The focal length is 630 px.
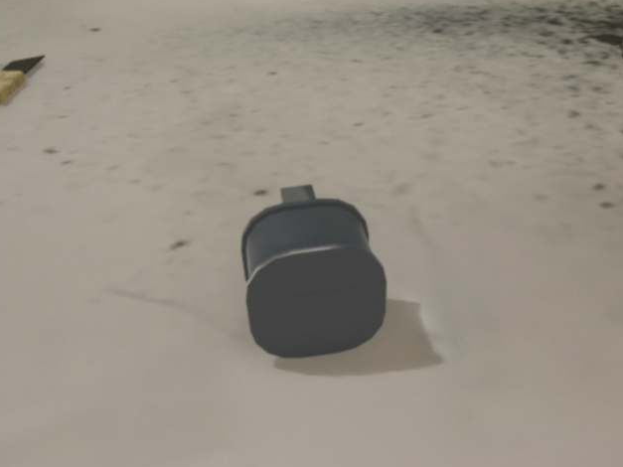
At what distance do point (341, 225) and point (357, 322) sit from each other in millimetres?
23

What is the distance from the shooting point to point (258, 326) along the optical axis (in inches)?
5.52

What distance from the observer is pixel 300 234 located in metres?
0.14

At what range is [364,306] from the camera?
5.57 inches

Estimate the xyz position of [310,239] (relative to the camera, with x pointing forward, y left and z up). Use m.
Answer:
(0.135, 0.000, -0.001)

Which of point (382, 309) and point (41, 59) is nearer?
point (382, 309)

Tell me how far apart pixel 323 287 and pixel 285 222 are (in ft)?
0.06

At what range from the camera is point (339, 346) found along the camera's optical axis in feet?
0.48

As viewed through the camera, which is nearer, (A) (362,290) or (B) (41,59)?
(A) (362,290)

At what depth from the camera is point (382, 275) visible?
137 millimetres

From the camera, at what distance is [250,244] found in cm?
14.4

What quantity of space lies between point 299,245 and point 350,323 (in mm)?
23

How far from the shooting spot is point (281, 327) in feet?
0.46

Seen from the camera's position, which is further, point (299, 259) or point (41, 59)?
point (41, 59)

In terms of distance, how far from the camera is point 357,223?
14.6 cm

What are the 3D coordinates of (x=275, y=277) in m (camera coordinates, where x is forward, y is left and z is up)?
(0.133, 0.008, -0.009)
